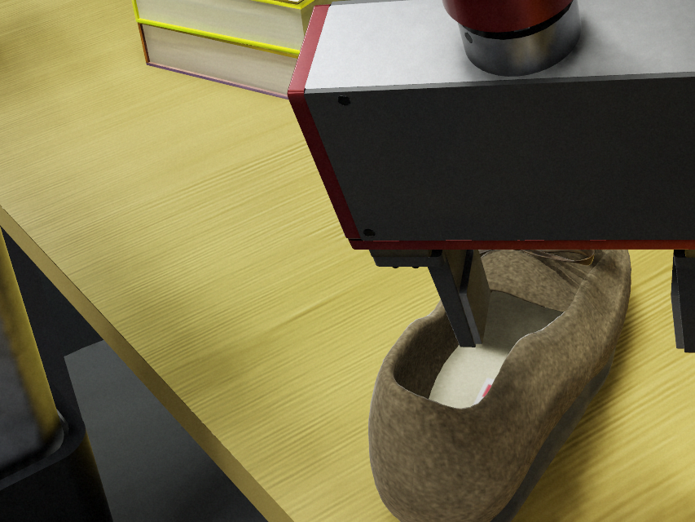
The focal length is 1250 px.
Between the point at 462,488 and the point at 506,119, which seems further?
the point at 462,488

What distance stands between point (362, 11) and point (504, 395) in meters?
0.193

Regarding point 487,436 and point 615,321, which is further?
point 615,321

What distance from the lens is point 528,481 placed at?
582 millimetres

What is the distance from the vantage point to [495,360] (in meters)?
0.621

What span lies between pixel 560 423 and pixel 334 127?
0.246m

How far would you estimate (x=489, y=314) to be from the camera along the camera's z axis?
0.673 meters

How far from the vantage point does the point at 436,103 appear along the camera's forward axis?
1.297ft

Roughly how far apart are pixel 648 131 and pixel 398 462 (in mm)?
197

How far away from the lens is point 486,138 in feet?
1.324

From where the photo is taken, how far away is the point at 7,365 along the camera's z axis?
0.547 m

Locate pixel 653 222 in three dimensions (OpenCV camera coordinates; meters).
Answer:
(0.103, -0.013, 0.420)

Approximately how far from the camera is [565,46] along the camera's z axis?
380 mm

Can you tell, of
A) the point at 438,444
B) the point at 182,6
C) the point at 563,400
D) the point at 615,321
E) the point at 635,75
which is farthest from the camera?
the point at 182,6

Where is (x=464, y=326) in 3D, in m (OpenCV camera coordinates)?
(0.048, 0.027, 0.508)

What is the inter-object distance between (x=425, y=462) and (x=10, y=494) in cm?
19.3

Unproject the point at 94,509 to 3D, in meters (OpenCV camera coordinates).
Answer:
(-0.121, 0.119, 0.603)

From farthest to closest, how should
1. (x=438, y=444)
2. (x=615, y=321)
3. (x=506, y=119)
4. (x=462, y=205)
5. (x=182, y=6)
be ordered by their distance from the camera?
(x=182, y=6)
(x=615, y=321)
(x=438, y=444)
(x=462, y=205)
(x=506, y=119)

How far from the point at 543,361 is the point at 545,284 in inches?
2.30

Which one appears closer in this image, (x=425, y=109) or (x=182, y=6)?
(x=425, y=109)

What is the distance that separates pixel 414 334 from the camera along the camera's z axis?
0.571 meters

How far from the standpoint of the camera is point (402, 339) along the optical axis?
0.564 metres

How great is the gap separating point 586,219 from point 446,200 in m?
0.048
